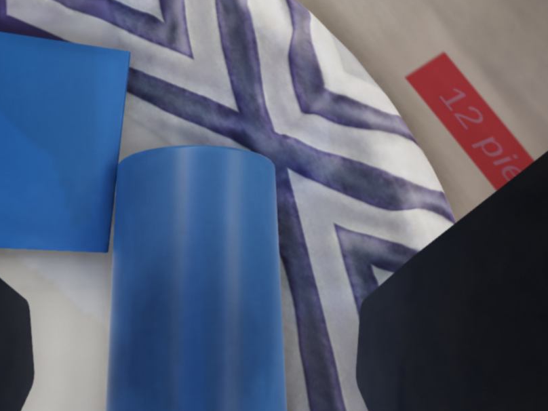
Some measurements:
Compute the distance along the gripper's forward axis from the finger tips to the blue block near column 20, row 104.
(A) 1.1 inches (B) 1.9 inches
(A) 1.1 inches
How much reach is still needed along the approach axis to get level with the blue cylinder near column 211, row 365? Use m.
0.005 metres
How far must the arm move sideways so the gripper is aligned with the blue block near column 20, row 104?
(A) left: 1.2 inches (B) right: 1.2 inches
(A) left: 1.2 inches
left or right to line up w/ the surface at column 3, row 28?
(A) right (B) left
(B) left
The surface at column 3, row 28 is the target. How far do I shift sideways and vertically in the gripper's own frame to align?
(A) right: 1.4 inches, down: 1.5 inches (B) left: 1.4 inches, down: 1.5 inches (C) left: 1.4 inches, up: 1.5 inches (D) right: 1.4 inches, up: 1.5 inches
(C) left: 1.4 inches, up: 1.5 inches
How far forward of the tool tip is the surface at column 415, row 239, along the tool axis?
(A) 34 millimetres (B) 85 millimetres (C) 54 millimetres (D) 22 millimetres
(D) 22 millimetres
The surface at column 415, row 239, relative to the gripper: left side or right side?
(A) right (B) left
(A) right
